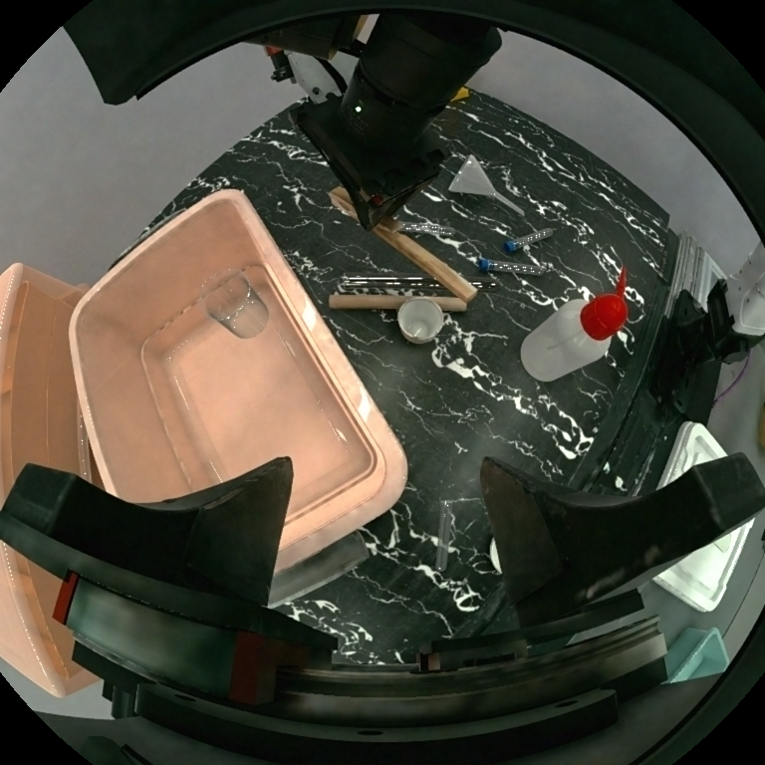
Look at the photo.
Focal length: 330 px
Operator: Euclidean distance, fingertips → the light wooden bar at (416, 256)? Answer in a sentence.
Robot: I'd put it at 180 millimeters.
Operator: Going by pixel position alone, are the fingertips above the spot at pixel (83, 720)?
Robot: Yes.
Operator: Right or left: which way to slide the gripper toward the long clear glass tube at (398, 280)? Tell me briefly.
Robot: Right for the long clear glass tube at (398, 280).
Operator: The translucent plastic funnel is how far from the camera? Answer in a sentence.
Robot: Its depth is about 359 millimeters.
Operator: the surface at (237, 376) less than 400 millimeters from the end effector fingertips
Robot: yes
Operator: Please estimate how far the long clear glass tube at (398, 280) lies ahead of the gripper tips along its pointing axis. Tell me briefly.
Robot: 252 millimeters in the pointing direction.
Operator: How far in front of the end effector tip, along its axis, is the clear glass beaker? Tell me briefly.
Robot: Approximately 239 millimeters.
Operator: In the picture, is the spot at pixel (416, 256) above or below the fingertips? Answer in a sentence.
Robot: In the picture, the spot at pixel (416, 256) is above the fingertips.
